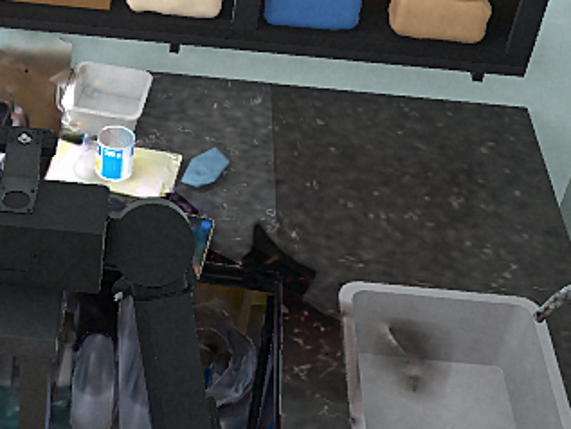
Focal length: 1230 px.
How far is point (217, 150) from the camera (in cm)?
247.9
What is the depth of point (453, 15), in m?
2.471
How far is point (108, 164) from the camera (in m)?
2.364
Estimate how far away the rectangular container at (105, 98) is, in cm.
249.0
